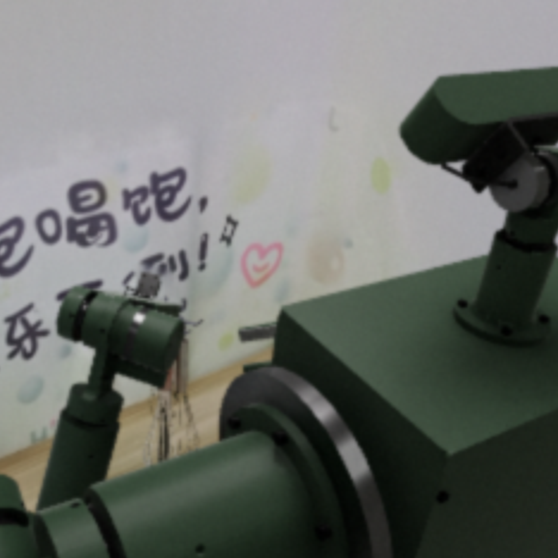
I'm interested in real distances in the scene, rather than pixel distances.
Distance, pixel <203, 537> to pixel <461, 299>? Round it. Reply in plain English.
My estimate is 0.27 meters.
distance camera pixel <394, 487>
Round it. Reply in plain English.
0.44 meters, roughly.
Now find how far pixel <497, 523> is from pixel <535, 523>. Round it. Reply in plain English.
Looks like 0.06 meters.
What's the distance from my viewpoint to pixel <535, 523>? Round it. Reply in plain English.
Close to 0.53 meters.
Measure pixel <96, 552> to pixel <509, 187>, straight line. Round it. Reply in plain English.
Close to 0.35 meters.
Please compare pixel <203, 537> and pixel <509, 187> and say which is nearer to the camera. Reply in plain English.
Pixel <203, 537> is closer to the camera.
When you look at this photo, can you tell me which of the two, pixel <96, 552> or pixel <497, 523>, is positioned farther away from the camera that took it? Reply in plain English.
Pixel <497, 523>.
